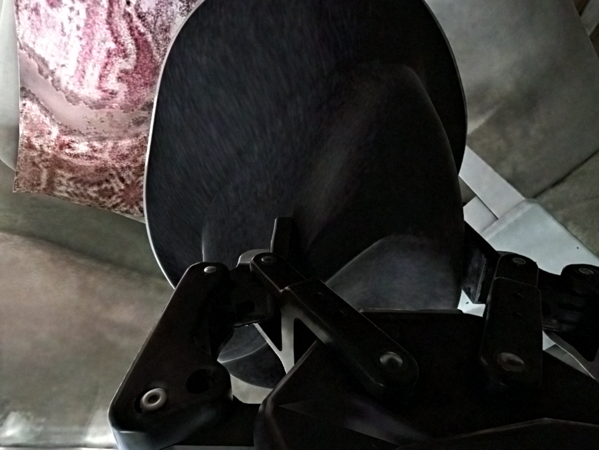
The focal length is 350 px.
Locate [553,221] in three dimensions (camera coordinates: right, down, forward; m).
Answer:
(0.245, -0.003, 0.339)

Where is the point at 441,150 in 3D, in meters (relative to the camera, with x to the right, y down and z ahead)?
(0.054, -0.028, 0.133)

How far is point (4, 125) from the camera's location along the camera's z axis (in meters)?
0.378

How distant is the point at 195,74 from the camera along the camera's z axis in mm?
183

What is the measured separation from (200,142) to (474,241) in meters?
0.149

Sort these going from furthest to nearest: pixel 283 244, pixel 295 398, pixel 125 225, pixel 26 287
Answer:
pixel 125 225 > pixel 26 287 > pixel 283 244 > pixel 295 398

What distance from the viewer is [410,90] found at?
14.5cm

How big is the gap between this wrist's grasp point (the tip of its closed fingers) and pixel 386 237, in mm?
51

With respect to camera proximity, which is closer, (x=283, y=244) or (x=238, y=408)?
(x=238, y=408)

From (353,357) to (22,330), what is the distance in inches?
17.65

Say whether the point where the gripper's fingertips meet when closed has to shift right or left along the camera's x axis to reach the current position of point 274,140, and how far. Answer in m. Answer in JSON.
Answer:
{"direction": "left", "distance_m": 0.045}

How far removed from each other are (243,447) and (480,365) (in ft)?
0.174

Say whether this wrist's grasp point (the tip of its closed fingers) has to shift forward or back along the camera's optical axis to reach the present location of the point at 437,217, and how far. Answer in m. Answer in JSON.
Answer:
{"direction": "back", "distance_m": 0.050}

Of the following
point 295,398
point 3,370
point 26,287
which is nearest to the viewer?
point 295,398

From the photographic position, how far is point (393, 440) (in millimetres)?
66

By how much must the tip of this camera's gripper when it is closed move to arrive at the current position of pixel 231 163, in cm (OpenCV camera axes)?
(-7.0, -3.6, 2.3)

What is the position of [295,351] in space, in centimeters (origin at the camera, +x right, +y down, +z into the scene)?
(-0.1, 3.7, 10.3)

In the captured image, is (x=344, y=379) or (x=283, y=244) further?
(x=283, y=244)

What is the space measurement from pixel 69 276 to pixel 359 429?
0.486 meters

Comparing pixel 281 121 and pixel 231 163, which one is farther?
pixel 231 163

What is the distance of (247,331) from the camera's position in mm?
173

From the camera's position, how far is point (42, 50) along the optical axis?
320 millimetres

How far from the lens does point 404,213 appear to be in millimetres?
118

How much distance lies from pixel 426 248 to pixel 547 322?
0.046 metres

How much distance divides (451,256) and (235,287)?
0.269 feet

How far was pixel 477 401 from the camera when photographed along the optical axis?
0.074m

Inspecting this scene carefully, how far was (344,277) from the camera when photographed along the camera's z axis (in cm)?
15.5
